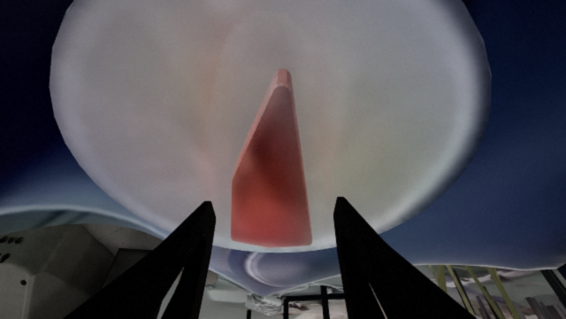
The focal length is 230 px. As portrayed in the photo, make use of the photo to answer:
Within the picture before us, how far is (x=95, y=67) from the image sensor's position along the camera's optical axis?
0.067 meters

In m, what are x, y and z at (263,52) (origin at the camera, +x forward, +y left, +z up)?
(0.074, 0.006, 0.035)

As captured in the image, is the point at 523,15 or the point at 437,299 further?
the point at 523,15

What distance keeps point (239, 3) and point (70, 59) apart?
0.049m

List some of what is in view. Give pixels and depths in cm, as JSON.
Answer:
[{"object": "red wedge", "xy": [268, 155], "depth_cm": 8.5}]

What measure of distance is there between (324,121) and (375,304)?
73mm

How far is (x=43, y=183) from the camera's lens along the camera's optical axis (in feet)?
0.391

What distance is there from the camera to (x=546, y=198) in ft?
0.603

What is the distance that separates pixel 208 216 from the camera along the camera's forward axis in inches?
4.01

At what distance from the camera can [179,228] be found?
8.4 centimetres

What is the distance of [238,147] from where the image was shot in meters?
0.106

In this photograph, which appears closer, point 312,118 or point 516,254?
point 312,118

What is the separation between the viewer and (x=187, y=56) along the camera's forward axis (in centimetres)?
7.2

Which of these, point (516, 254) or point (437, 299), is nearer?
point (437, 299)

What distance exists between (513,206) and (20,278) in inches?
27.92

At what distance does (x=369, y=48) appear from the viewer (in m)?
0.068

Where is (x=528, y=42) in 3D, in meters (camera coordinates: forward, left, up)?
(0.103, -0.111, 0.053)

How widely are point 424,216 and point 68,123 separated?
0.254 metres
